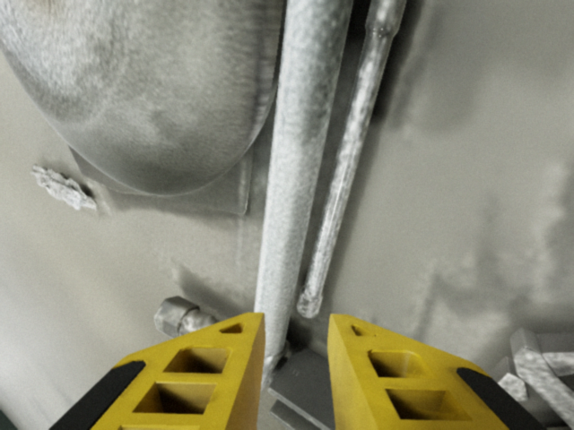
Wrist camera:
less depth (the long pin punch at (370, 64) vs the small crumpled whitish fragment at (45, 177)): long pin punch
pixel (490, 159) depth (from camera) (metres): 0.125
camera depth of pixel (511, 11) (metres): 0.104
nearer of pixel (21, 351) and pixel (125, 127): pixel (125, 127)
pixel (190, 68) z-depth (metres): 0.129
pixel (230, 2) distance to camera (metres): 0.116
